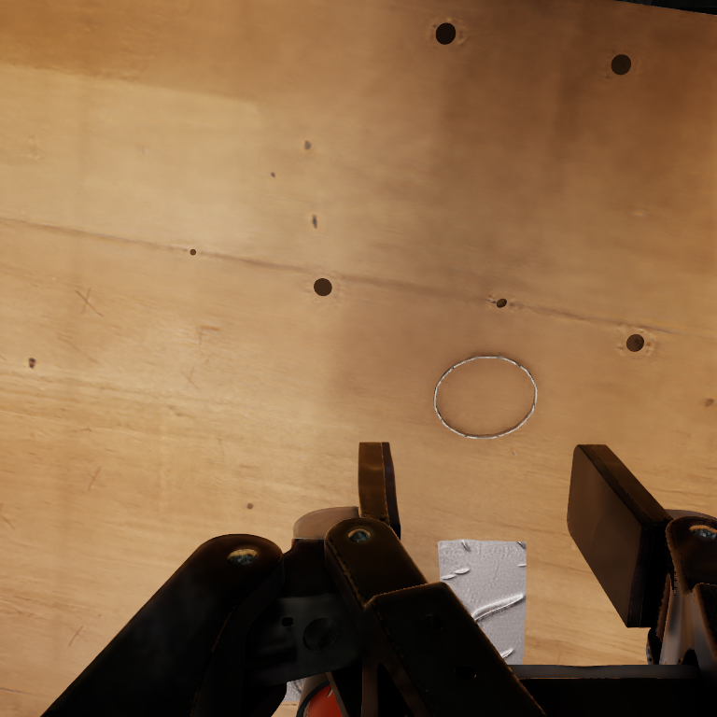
| the rubber band seen at 535,390 observed depth | 37.3 cm |
| depth reading for point 81,216 | 37.5 cm |
| camera depth of point 310,180 | 35.8 cm |
